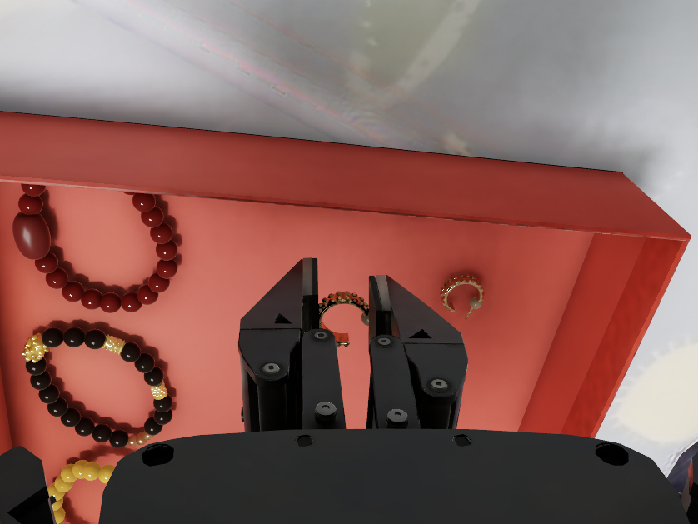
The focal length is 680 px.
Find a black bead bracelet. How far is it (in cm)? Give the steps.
Pixel: (103, 433)
Opposite edges: (25, 358), (172, 413)
Size in the image = sqrt((172 - 25)**2 + (413 - 358)**2) = 157 px
Physical size ~ 6.5 cm
Depth = focal length * physical size / size in the image = 680 * 6.5 / 157 = 28.2 cm
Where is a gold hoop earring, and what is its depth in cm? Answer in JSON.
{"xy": [326, 304], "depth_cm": 19.9}
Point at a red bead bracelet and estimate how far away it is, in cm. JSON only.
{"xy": [33, 224], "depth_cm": 23.8}
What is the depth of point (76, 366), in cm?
28.7
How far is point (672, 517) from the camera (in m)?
0.083
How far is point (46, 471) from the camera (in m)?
0.319
